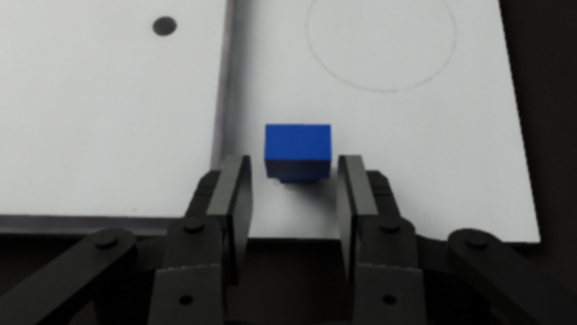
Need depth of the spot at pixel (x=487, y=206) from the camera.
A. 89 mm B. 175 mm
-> B
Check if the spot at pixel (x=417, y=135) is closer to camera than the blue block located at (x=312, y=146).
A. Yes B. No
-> B
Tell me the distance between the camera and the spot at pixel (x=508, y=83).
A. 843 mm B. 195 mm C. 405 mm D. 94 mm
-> B
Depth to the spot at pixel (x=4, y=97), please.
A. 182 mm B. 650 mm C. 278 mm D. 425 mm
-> A
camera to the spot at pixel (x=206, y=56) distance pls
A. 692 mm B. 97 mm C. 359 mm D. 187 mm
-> D
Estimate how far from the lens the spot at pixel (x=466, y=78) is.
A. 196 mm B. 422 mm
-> A
